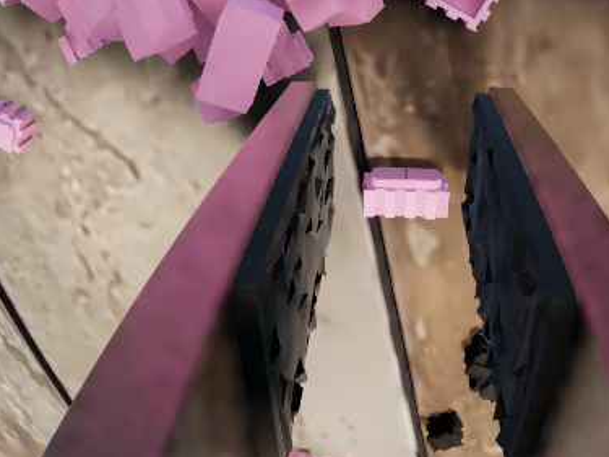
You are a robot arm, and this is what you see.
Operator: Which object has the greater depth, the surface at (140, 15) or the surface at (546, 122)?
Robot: surface at (546, 122)
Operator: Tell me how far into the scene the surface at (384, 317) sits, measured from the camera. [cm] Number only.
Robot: 12.4
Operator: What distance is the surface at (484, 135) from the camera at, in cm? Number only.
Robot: 7.2
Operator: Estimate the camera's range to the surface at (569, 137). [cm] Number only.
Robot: 9.7
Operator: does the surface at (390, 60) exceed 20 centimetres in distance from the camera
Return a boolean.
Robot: False
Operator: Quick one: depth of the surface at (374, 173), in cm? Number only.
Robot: 10.3
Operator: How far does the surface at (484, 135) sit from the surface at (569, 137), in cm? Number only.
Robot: 3.6
